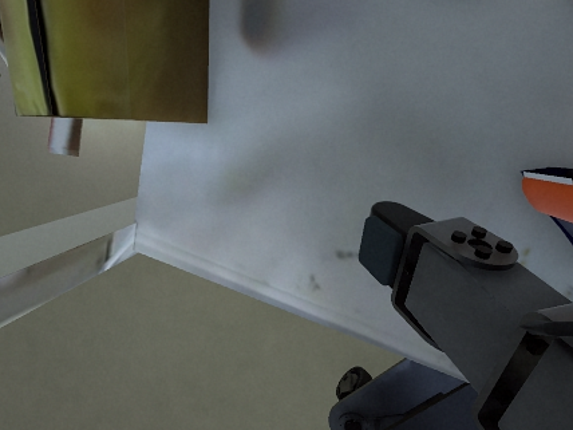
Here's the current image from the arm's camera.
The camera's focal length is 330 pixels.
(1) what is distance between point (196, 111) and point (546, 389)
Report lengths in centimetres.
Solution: ~26.2 centimetres
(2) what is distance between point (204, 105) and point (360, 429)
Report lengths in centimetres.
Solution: ~97.7 centimetres
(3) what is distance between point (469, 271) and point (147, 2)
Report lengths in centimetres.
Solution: ~21.7 centimetres
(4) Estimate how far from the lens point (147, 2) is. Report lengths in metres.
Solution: ~0.191 metres
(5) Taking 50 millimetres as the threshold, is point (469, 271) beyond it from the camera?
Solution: yes
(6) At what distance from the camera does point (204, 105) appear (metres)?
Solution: ~0.276 metres
